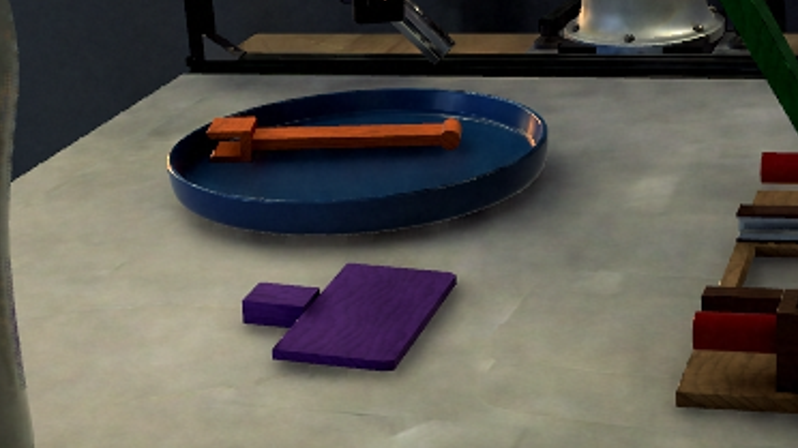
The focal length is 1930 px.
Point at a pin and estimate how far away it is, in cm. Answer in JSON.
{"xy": [728, 329], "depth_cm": 91.1}
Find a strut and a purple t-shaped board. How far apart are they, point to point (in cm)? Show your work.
Strut: at (258, 138), depth ≈ 130.9 cm
Purple t-shaped board: at (370, 301), depth ≈ 106.0 cm
Difference across the image ≈ 13.9 cm
Depth difference = 130.9 - 106.0 = 24.9 cm
Distance = √(difference across the image² + depth difference²) = √(13.9² + 24.9²) = 28.5 cm
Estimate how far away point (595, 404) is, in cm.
93.1
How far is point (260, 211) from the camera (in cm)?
118.1
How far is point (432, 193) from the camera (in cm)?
116.7
